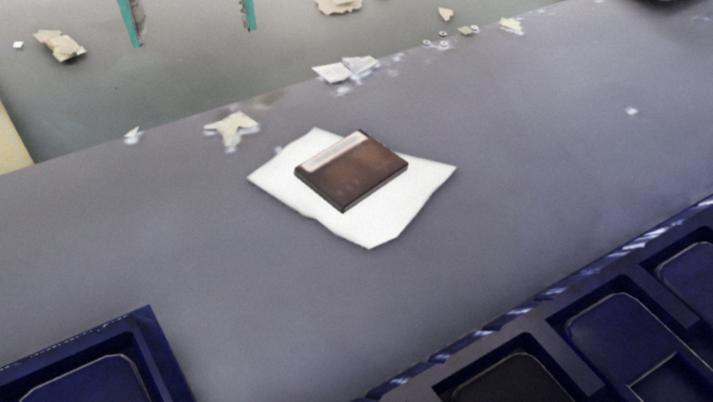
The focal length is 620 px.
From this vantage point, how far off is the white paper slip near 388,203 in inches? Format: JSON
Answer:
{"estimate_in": 13.5}
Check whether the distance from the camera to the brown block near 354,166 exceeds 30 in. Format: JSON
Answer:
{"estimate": false}
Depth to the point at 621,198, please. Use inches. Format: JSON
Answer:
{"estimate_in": 14.5}
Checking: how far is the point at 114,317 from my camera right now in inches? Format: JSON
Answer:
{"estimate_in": 11.1}
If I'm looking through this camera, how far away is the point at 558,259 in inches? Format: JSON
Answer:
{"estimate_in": 13.0}
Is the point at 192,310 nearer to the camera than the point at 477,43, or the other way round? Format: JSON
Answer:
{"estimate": "point at 192,310"}
